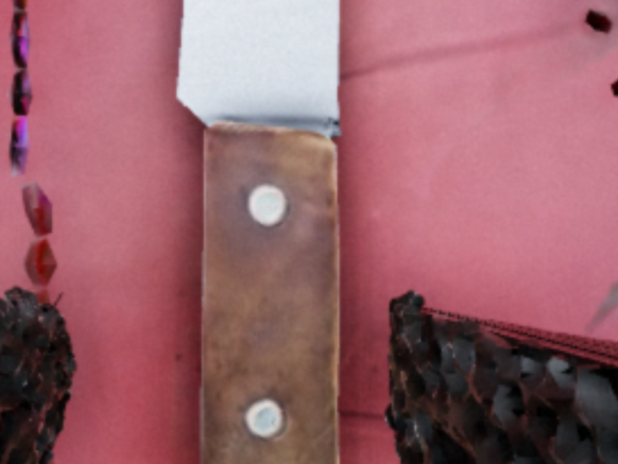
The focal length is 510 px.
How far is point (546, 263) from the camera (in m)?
0.10
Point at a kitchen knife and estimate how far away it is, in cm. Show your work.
Pixel: (277, 324)
Opposite edges: (203, 274), (339, 273)
Span in pixels = √((339 - 203)² + (274 - 273)²) = 136 px
Physical span ≈ 2.3 cm
Depth = focal length × physical span / span in pixels = 510 × 2.3 / 136 = 8.6 cm
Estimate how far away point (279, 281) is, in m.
0.09
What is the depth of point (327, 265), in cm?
8.7
